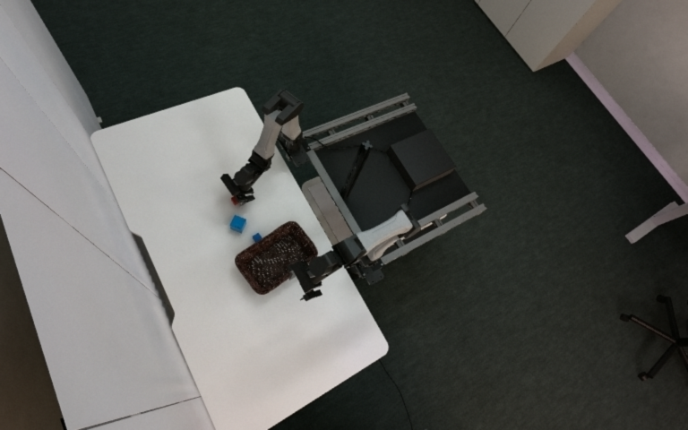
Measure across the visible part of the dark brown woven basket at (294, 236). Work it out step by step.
Physical size: about 30.1 cm
Edges: (245, 279), (306, 234)
Size in the image = sqrt((306 - 245)^2 + (279 - 234)^2) = 76 px
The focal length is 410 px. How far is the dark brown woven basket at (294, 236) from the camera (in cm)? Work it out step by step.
Distance from the camera = focal length * physical size / size in the image = 410 * 30.1 / 76 = 162.4 cm
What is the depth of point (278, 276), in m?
1.651
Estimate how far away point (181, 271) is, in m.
1.597
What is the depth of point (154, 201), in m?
1.682
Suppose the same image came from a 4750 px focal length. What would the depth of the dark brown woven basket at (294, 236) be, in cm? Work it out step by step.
Distance from the camera = focal length * physical size / size in the image = 4750 * 30.1 / 76 = 1881.2 cm
